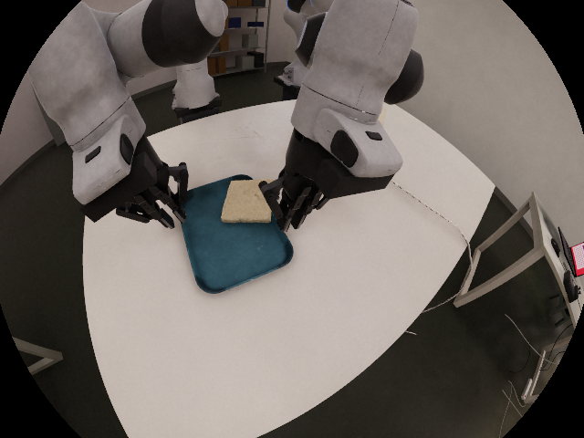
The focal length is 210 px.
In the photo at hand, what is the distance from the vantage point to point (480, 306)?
3.436 feet

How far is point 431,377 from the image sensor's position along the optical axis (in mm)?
777

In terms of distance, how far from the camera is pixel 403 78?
197mm

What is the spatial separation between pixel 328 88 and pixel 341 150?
0.06 meters

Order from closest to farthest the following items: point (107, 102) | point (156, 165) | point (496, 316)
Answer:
point (107, 102) < point (156, 165) < point (496, 316)

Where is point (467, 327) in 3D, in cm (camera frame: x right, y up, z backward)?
(122.7, -75.5, -95.6)

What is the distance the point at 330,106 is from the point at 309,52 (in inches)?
3.18

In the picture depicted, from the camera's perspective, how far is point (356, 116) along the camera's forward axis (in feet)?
0.54

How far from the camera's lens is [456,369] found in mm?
785

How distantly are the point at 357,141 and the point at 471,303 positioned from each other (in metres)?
1.72

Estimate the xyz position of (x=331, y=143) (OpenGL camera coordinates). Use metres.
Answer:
(0.035, 0.066, -0.174)

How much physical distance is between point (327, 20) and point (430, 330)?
145.1 cm

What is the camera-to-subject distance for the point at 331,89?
154 millimetres

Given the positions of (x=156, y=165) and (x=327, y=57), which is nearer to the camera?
(x=327, y=57)

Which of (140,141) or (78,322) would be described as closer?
(140,141)

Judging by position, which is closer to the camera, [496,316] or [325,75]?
[325,75]

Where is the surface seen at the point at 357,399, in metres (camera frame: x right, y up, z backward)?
(0.325, -0.897, -0.733)

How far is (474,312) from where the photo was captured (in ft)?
3.34

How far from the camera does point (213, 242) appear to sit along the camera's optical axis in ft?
1.16

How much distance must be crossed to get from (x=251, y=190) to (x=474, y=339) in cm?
170.3

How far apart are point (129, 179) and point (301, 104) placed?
177 millimetres

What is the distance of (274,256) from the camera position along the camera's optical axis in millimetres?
351

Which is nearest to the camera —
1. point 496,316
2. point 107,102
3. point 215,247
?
point 107,102
